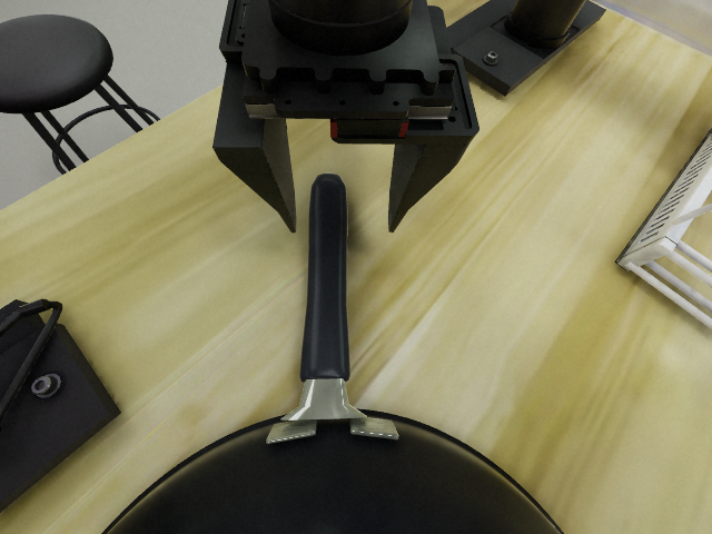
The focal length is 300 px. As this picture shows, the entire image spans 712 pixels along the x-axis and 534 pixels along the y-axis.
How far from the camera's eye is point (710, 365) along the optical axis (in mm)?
217

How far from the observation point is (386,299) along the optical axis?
223 mm

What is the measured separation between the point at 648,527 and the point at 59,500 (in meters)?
0.34

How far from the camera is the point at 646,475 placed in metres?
0.19

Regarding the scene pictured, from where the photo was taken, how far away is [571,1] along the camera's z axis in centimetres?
29.0

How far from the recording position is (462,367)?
207mm

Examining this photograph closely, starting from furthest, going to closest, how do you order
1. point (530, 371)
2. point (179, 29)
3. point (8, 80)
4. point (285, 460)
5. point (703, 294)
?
point (179, 29), point (8, 80), point (703, 294), point (530, 371), point (285, 460)

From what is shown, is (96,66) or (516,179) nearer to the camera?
(516,179)

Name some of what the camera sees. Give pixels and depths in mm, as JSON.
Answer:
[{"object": "white wire dish rack", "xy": [683, 187], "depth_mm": 256}]

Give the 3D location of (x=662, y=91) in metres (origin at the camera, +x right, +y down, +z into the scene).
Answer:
(0.338, -0.193, 0.333)

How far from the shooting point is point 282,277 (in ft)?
0.74

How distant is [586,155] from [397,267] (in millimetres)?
225

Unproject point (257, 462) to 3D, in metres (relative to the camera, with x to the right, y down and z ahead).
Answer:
(-0.045, 0.090, 0.138)

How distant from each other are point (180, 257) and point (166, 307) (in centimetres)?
3.9

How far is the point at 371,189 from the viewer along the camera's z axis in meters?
0.26

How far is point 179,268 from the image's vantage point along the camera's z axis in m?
0.22

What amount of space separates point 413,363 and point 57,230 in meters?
0.28

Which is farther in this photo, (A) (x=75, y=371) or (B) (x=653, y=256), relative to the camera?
(B) (x=653, y=256)
